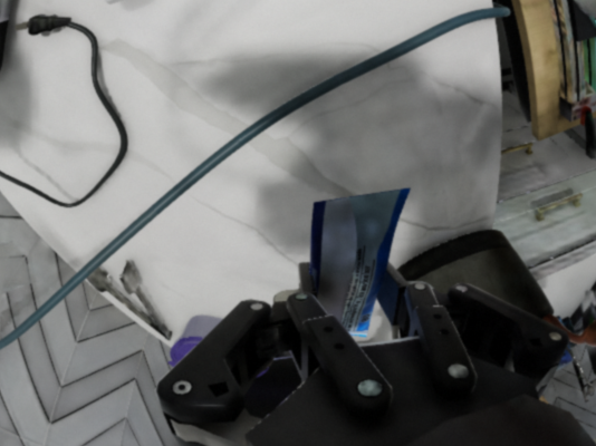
what is distance of the black power cord located at (37, 27) to the camera
In centimetres, please. Digits only.
Answer:
14.9
Are the camera and the dark teal cable located at (374, 60) separated by more than 40cm? Yes or no?
Answer:
no
How much distance separates the camera from the surface at (219, 29), in centimetres? Digits only.
Answer:
19.5
Which sits closer to the camera, the surface at (279, 394) or the surface at (400, 245), in this frame?
Answer:
surface at (400, 245)
What is the Euclidean distance between the surface at (442, 232) and the black power cord located at (37, 27), in centimetres? Digits only.
Answer:
48.7
